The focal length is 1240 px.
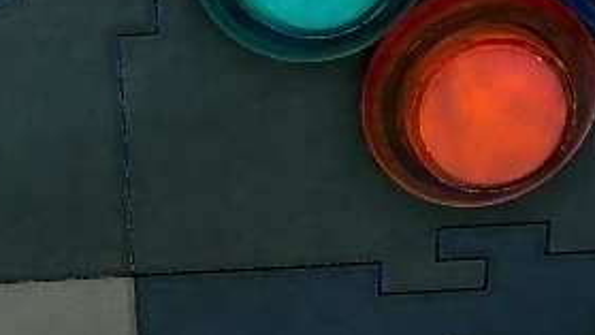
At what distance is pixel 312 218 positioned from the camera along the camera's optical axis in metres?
0.184

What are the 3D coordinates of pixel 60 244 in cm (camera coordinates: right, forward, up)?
(-3.5, 18.1, -1.1)

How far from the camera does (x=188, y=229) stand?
0.599 feet

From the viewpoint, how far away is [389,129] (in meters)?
0.175

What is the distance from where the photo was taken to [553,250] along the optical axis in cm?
19.1

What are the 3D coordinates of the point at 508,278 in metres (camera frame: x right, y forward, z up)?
(0.032, 0.192, -0.017)

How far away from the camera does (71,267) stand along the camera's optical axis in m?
0.183

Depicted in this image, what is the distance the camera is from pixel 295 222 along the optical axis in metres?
0.184

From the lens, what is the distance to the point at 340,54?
171mm

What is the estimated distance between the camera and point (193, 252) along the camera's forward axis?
184 millimetres

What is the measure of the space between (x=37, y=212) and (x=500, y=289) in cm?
7.1

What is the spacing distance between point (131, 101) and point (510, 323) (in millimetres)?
69

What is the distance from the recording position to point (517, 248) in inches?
7.49

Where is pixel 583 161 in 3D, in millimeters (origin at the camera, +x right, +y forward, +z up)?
(41, 185, 1)
